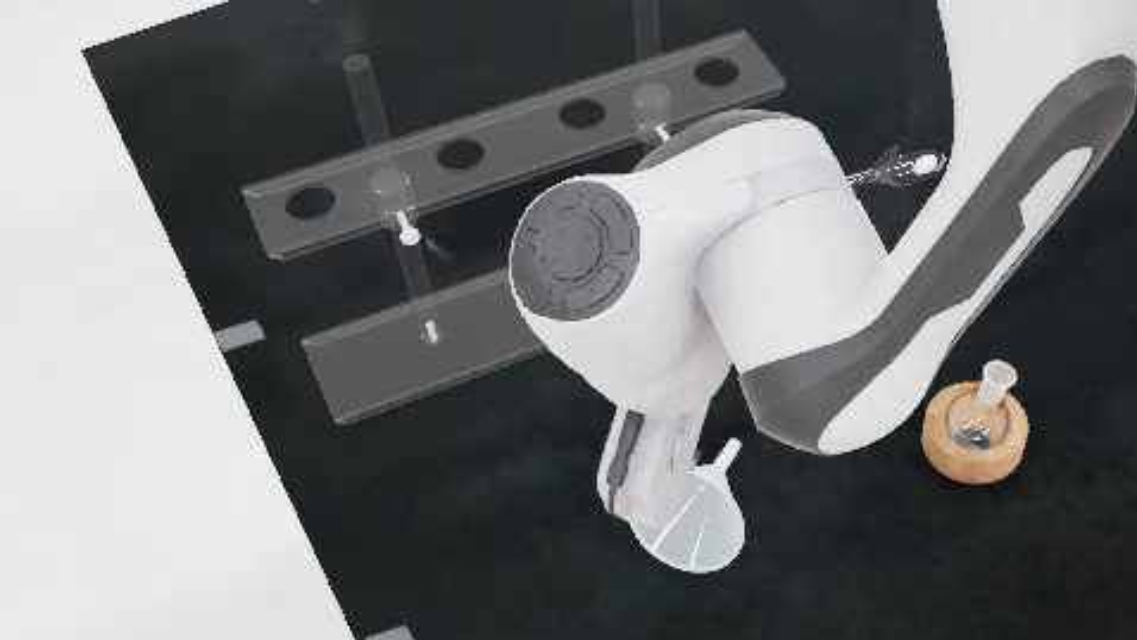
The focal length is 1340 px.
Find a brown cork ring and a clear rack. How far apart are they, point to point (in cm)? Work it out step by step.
Brown cork ring: pixel (938, 443), depth: about 102.3 cm
Clear rack: pixel (405, 189), depth: about 96.1 cm
Gap in the image plane: about 43.1 cm
Depth gap = 102.3 - 96.1 = 6.2 cm
Total distance = sqrt(gap in the image plane^2 + depth gap^2) = sqrt(43.1^2 + 6.2^2) = 43.5 cm
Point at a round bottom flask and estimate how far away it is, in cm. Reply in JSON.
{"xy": [964, 422], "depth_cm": 101.5}
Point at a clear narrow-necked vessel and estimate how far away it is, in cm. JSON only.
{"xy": [921, 155], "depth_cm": 125.3}
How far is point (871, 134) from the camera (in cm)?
128.0
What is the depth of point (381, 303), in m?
1.146
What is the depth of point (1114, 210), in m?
1.220
